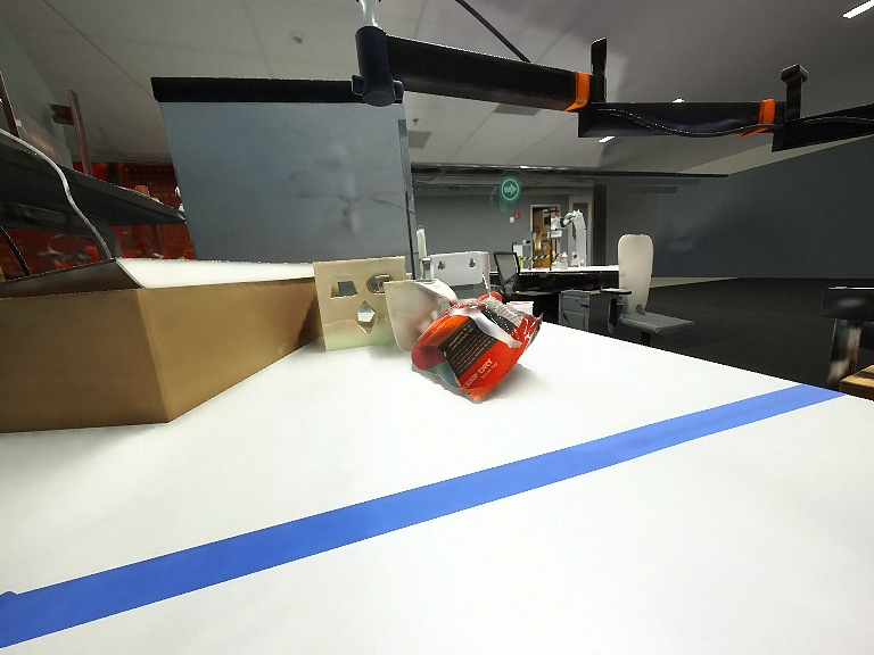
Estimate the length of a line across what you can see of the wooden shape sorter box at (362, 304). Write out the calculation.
True size ≈ 14.2 cm
Edge pixels: (358, 259), (367, 346)
Size in pixels = √((367 − 358)² + (346 − 259)²) = 87 px
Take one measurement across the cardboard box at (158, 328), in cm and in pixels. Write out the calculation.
True size ≈ 14.8 cm
Edge pixels: (154, 259), (164, 422)
Size in pixels = √((164 − 154)² + (422 − 259)²) = 163 px
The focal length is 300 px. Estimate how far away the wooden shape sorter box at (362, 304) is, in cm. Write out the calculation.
Depth = focal length × true size / size in pixels = 300 × 14.2 / 87 = 49.0 cm
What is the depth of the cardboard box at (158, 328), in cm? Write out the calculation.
Depth = focal length × true size / size in pixels = 300 × 14.8 / 163 = 27.2 cm
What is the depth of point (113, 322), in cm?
25.1
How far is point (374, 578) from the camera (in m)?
0.118
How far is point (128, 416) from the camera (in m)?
0.267
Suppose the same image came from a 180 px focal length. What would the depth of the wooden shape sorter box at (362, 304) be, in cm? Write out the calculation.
Depth = focal length × true size / size in pixels = 180 × 14.2 / 87 = 29.4 cm
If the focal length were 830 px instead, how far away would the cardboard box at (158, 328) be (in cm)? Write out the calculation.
Depth = focal length × true size / size in pixels = 830 × 14.8 / 163 = 75.4 cm
